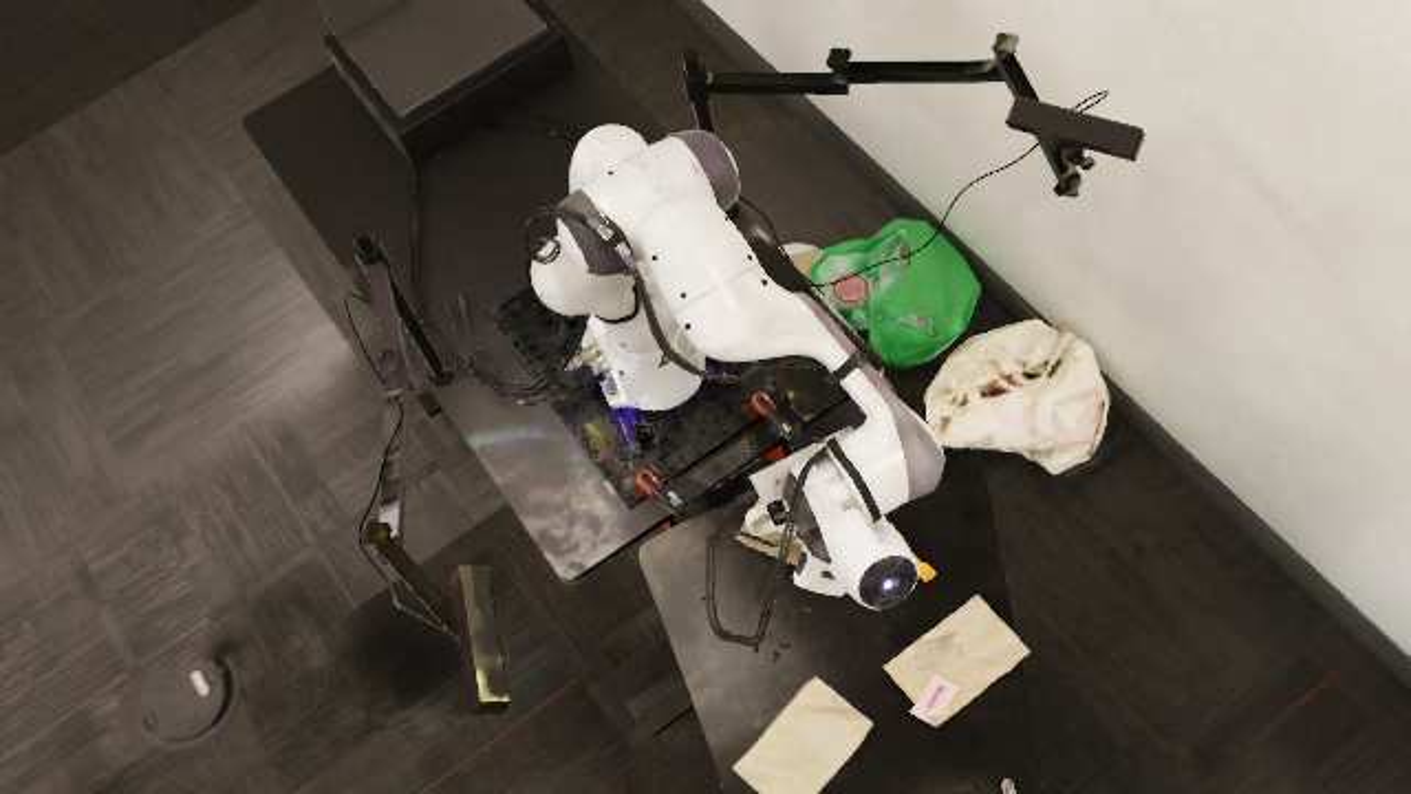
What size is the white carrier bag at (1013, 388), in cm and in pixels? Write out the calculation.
Real size ≈ 36.6 cm
Edges: (939, 370), (1106, 411)
Size in the image = √((1106 − 939)² + (411 − 370)²) = 172 px
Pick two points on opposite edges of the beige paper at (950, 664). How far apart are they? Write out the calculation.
Real size ≈ 16.2 cm
Edges: (910, 696), (1004, 622)
Size in the image = √((1004 − 910)² + (696 − 622)²) = 120 px
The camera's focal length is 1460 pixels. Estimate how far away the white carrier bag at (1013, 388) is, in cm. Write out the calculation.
Depth = focal length × real size / size in the image = 1460 × 36.6 / 172 = 310.7 cm
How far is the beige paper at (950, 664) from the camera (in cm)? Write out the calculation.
Depth = focal length × real size / size in the image = 1460 × 16.2 / 120 = 197.1 cm
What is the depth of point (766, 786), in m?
1.89
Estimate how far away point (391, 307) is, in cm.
204.2
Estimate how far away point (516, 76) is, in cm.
260.4
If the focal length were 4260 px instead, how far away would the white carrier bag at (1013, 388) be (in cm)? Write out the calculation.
Depth = focal length × real size / size in the image = 4260 × 36.6 / 172 = 906.5 cm
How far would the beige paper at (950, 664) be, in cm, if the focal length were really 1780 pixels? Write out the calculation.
Depth = focal length × real size / size in the image = 1780 × 16.2 / 120 = 240.3 cm
